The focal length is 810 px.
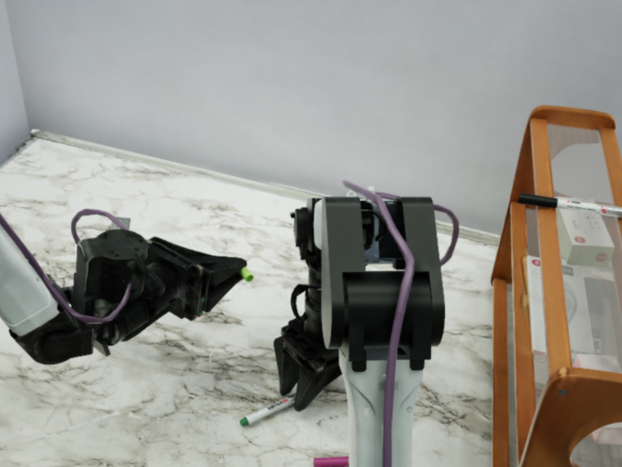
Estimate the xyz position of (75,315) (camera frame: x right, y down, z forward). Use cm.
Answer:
(-24.5, 8.6, 84.8)

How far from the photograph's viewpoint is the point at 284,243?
4.279 feet

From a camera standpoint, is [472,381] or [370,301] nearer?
[370,301]

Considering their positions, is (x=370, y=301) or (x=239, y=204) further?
(x=239, y=204)

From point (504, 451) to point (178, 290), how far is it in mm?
432

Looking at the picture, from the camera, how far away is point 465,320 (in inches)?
46.43

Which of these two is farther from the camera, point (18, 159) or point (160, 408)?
point (18, 159)

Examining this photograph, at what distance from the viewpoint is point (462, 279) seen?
1.25 m

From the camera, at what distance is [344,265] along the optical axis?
641 mm

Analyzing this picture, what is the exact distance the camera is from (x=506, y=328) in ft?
3.73

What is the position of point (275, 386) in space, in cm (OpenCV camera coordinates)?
(-4.6, 19.9, 105.9)

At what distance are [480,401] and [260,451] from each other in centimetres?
29.6

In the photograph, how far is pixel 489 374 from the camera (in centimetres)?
109.5

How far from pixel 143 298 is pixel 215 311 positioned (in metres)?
0.25

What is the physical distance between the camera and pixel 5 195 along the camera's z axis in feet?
4.50

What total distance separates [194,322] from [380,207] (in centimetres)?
54.1

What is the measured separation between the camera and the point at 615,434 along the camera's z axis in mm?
803
